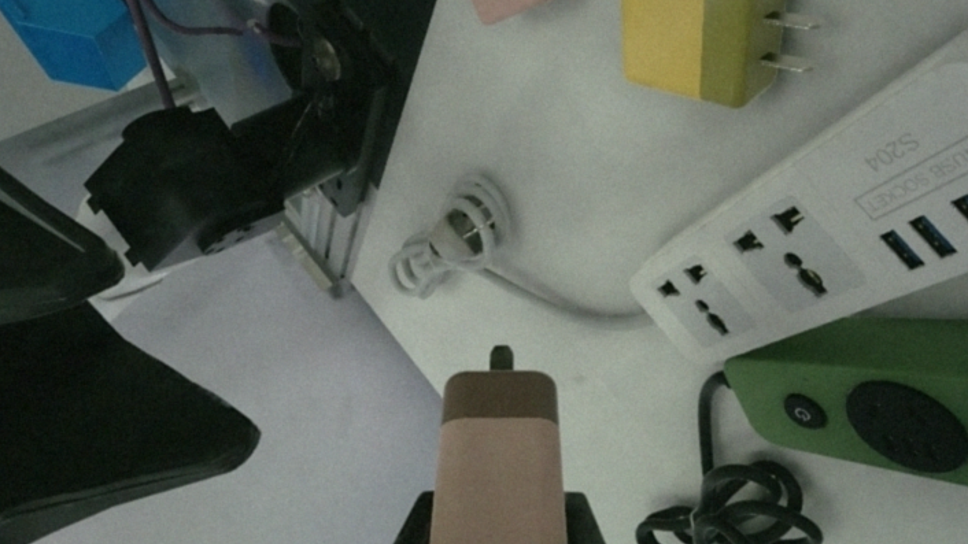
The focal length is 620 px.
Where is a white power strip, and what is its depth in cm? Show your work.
Pixel: (857, 241)
Endpoints: (825, 130), (934, 283)
Span in pixels = √((934 − 825)² + (283 − 130)²) = 188 px
True span ≈ 5.1 cm
Distance from the camera = focal length × true span ÷ span in pixels = 620 × 5.1 ÷ 188 = 16.8 cm
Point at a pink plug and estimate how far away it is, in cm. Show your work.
Pixel: (487, 435)
Endpoints: (434, 483), (563, 483)
Span in pixels = 563 − 434 = 129 px
True span ≈ 2.6 cm
Distance from the camera = focal length × true span ÷ span in pixels = 620 × 2.6 ÷ 129 = 12.5 cm
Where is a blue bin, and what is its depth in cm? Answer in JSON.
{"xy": [67, 4], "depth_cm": 71.1}
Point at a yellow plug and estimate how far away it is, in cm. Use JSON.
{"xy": [715, 22], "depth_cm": 18.0}
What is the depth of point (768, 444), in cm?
30.7
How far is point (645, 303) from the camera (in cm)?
26.6
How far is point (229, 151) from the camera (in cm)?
38.7
